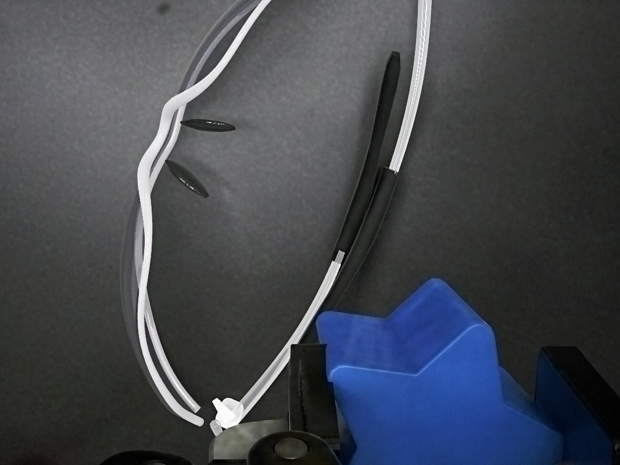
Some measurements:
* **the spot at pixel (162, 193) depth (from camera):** 9.9 inches
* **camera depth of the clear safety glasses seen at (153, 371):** 8.7 inches
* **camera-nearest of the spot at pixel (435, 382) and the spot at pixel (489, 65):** The spot at pixel (435, 382)
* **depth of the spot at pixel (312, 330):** 9.1 inches
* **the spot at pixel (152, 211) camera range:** 9.9 inches
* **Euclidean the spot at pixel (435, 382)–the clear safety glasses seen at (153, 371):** 3.8 inches
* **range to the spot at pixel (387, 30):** 9.7 inches
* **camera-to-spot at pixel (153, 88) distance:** 9.7 inches
